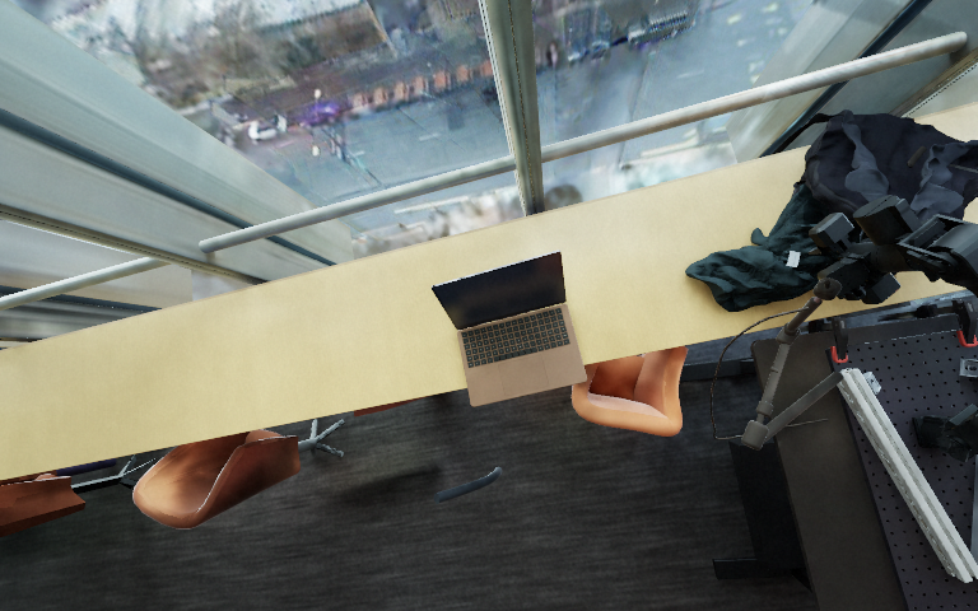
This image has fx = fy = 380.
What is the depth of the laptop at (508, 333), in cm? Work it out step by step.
Actual size ≈ 32.3 cm
Opposite edges: (459, 347), (570, 316)
Size in the image = sqrt((570 - 459)^2 + (347 - 316)^2) = 115 px
Depth = focal length * actual size / size in the image = 380 * 32.3 / 115 = 106.7 cm
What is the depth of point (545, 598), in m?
1.652
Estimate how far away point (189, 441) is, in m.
1.213
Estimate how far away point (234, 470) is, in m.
1.226
